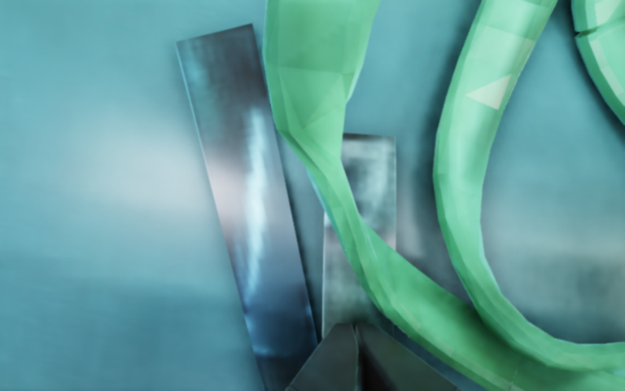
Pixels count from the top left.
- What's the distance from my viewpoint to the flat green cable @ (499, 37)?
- 9.8 cm.
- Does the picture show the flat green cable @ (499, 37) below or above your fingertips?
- Above.
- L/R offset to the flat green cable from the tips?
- 3.2 cm right.
